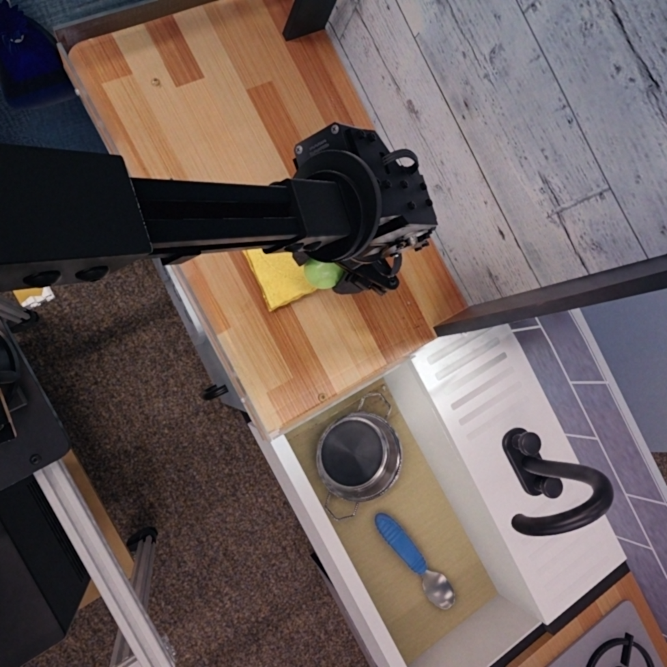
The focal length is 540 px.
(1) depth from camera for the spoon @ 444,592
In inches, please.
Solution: 25 inches
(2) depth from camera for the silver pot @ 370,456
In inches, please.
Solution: 25 inches
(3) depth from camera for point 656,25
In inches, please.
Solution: 11 inches
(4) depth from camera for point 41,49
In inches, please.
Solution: 18 inches
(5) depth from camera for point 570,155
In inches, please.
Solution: 14 inches
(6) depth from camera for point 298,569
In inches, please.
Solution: 40 inches
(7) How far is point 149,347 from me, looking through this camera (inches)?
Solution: 39 inches
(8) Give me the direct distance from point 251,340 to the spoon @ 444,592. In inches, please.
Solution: 15 inches
